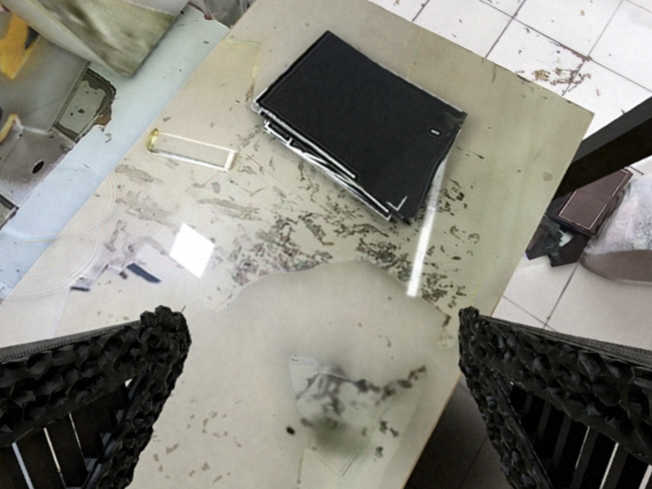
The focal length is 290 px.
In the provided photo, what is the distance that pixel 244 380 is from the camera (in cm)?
17.6

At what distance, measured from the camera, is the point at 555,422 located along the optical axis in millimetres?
62

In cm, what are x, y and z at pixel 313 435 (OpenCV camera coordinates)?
(-0.7, 11.4, 17.1)

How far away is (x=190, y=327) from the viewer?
182 mm

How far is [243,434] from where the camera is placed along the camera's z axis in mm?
171

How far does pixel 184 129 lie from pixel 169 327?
0.560 ft

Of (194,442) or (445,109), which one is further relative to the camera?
(445,109)

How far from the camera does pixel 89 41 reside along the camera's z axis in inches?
7.72

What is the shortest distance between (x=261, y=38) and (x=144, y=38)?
9.4 centimetres

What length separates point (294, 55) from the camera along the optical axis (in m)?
0.22

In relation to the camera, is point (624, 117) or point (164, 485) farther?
point (624, 117)

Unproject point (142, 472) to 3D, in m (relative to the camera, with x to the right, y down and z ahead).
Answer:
(-0.107, 0.133, 0.168)

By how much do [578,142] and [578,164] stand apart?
24.0 centimetres

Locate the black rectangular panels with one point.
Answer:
[390, 111]

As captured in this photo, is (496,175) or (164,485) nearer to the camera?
(164,485)

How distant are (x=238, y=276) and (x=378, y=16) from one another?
0.23 metres

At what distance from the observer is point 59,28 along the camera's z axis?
0.631ft

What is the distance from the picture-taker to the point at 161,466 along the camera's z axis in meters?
0.17
